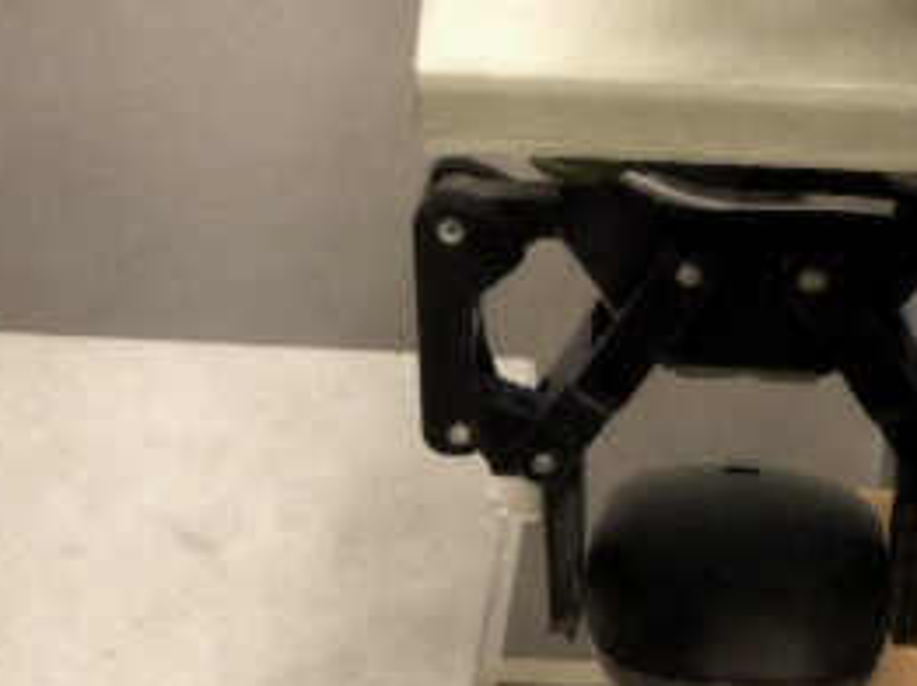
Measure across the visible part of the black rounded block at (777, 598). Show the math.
True size ≈ 6.7 cm
Edge pixels: (584, 598), (889, 598)
Size in the image = 889 − 584 = 305 px
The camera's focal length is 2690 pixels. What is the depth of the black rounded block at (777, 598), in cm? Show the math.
Depth = focal length × true size / size in the image = 2690 × 6.7 / 305 = 59.1 cm
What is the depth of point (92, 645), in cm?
60.0
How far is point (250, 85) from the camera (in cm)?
75.7
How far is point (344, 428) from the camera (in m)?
0.687
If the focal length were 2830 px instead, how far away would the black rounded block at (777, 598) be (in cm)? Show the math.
Depth = focal length × true size / size in the image = 2830 × 6.7 / 305 = 62.2 cm
